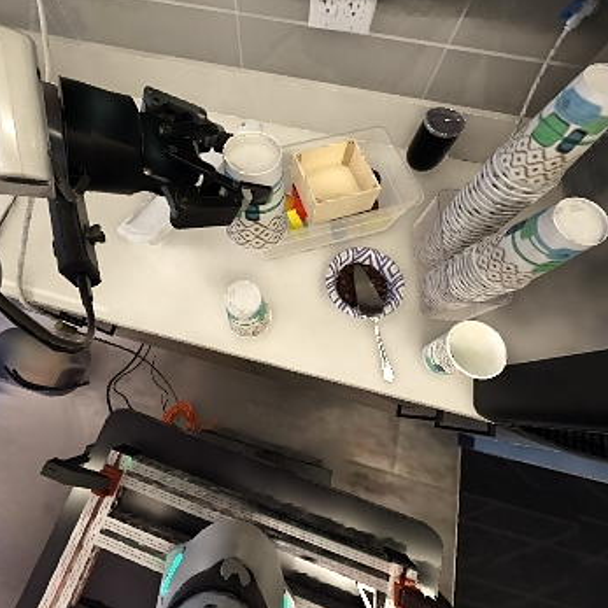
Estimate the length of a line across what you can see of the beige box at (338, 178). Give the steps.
Physical span ≈ 14.8 cm
Opposite edges: (296, 190), (371, 170)
Span in pixels = √((371 − 296)² + (190 − 170)²) = 78 px
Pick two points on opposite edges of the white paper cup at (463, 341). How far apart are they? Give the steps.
Physical span ≈ 8.6 cm
Opposite edges: (463, 321), (463, 374)
Span in pixels = 374 − 321 = 53 px
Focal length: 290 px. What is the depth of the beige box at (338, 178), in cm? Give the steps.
Depth = focal length × physical span / span in pixels = 290 × 14.8 / 78 = 55.0 cm
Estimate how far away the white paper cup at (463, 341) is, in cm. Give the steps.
Depth = focal length × physical span / span in pixels = 290 × 8.6 / 53 = 47.1 cm
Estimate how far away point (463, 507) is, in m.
1.195
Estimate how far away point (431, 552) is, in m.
0.458
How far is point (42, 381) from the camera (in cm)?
118.4
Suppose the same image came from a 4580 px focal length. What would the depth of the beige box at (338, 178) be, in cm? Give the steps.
Depth = focal length × physical span / span in pixels = 4580 × 14.8 / 78 = 869.0 cm
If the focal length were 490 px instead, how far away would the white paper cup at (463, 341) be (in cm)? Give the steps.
Depth = focal length × physical span / span in pixels = 490 × 8.6 / 53 = 79.5 cm
